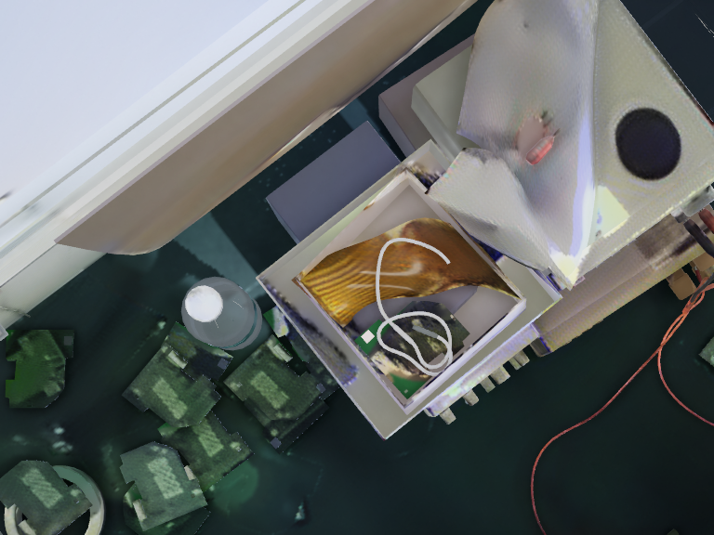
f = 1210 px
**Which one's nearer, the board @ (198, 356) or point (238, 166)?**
I'd say point (238, 166).

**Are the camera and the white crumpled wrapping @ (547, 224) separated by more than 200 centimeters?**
no

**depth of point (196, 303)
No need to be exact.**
Estimated at 105 centimeters.

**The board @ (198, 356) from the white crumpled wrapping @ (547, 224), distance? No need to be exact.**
~40 centimeters

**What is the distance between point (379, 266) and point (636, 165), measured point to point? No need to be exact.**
About 24 centimeters.

